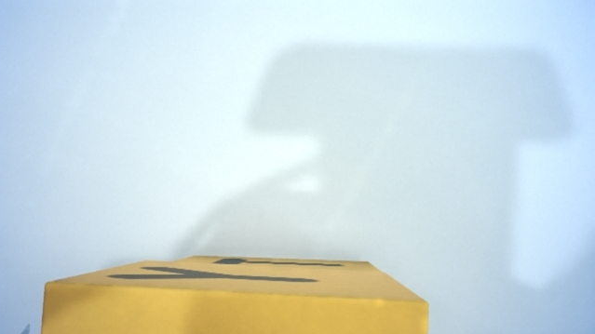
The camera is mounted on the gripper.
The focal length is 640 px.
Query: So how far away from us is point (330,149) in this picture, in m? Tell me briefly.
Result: Point (330,149) has a depth from the camera of 0.181 m.
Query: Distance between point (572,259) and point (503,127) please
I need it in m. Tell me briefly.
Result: The straight-line distance between point (572,259) and point (503,127) is 0.041 m.
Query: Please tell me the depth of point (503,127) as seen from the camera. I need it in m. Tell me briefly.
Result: Point (503,127) has a depth from the camera of 0.180 m.
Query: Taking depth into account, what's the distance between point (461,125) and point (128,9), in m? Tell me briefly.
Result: Measured point to point, point (461,125) and point (128,9) are 0.102 m apart.
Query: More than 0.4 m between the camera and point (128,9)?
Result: no
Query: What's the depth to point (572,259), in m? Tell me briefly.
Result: Point (572,259) sits 0.177 m from the camera.
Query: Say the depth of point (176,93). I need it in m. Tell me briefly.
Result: The distance from the camera to point (176,93) is 0.184 m.
